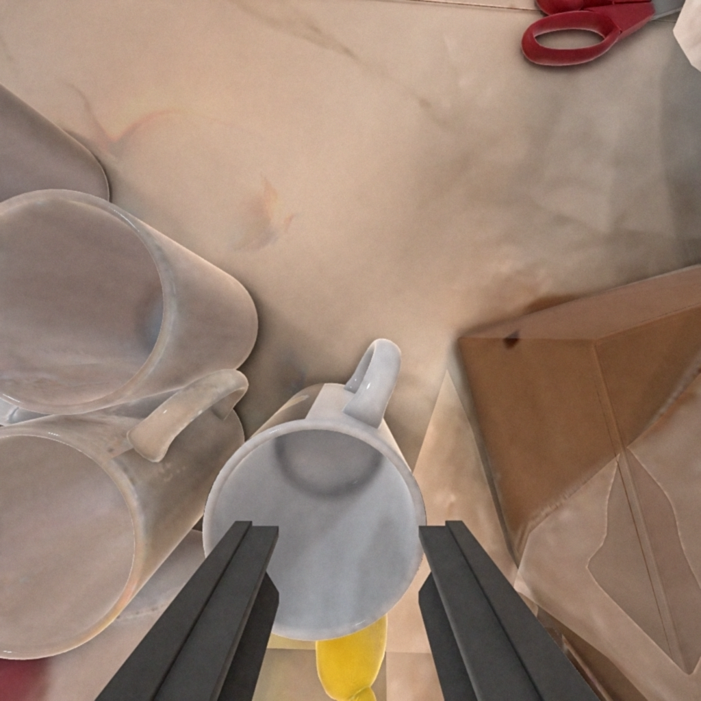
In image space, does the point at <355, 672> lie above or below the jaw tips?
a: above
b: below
b
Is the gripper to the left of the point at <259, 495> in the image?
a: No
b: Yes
a
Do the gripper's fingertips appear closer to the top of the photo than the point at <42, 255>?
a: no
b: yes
a
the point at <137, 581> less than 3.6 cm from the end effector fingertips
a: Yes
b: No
b
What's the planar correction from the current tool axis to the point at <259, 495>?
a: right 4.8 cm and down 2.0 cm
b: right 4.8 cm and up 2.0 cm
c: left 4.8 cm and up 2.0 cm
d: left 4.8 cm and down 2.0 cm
d
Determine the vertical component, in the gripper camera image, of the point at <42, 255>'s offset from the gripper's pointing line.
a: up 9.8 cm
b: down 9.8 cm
a
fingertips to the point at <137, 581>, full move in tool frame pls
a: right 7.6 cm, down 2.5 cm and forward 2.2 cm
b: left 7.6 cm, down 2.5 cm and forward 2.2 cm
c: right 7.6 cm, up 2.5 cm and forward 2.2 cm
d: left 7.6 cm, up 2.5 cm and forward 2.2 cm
b
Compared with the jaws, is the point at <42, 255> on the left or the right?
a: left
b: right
a
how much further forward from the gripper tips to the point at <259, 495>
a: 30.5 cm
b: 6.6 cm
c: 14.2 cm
b
